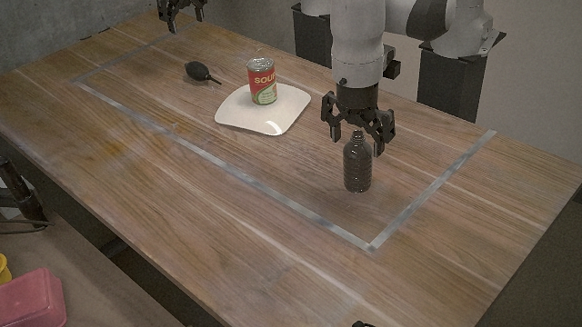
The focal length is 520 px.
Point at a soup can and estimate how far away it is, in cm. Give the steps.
Location: (265, 86)
Endpoints: (259, 56), (264, 105)
Size in the image = sqrt((264 - 259)**2 + (105 - 56)**2) = 49 px
Physical size ~ 11.9 cm
Distance = focal length * physical size / size in the image = 520 * 11.9 / 49 = 126.3 cm
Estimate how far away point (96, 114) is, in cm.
137.4
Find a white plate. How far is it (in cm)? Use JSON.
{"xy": [241, 108], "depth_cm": 129.8}
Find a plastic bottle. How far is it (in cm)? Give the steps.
Location: (356, 163)
Endpoints: (343, 161), (372, 161)
Size in the image = 372 - 343 = 29 px
Physical size ~ 5.7 cm
Distance = focal length * physical size / size in the image = 520 * 5.7 / 29 = 102.2 cm
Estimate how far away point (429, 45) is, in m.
1.512
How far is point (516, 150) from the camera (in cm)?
114.0
